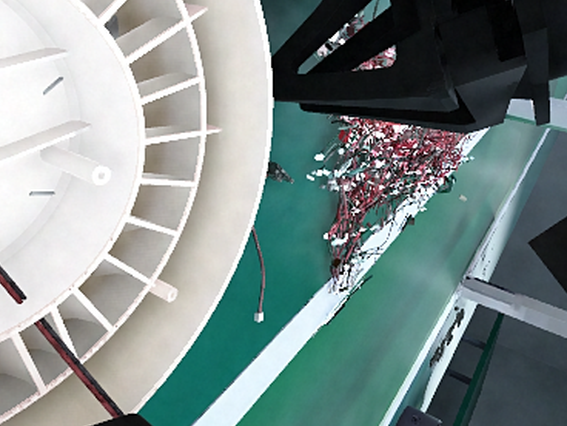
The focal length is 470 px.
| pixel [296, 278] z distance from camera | 13 in |
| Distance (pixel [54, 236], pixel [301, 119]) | 6 in |
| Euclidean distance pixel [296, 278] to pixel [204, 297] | 8 in |
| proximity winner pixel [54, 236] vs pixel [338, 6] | Pixel [54, 236] |
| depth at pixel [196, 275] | 6 in |
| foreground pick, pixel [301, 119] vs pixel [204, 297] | Pixel [204, 297] |
